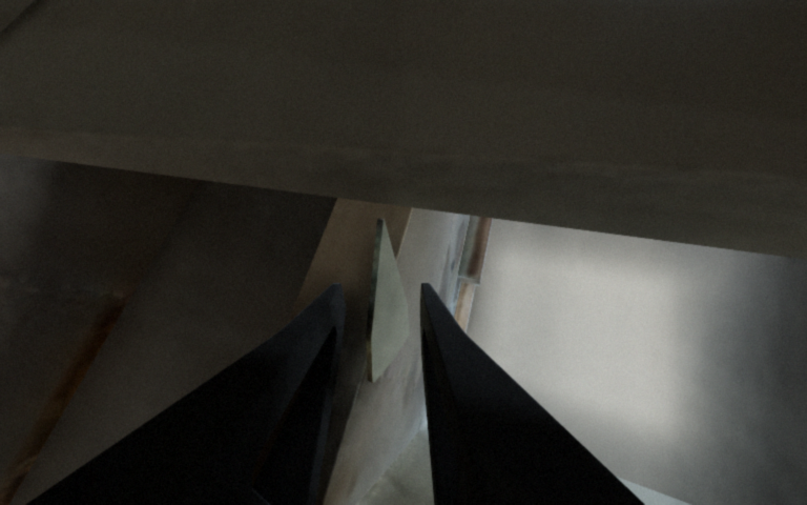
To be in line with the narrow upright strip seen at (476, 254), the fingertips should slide 9 cm to the right.
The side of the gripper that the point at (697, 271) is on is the right.
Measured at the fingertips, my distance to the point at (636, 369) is 37 cm.
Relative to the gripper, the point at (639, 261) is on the right.
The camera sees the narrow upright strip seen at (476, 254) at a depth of 30 cm.
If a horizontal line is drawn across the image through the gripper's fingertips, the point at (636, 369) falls below it.
